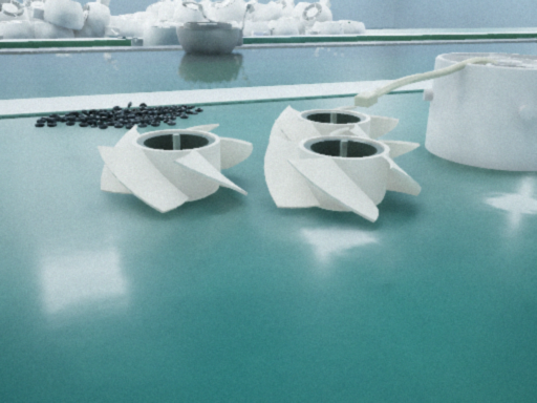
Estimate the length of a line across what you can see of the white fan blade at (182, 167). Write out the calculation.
Real size ~ 4.0 cm
Opposite edges: (102, 169), (230, 167)
Size in pixels = sqrt((230 - 102)**2 + (169 - 167)**2) = 128 px
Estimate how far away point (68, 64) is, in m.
0.46
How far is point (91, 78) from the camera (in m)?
0.40
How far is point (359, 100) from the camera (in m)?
0.14
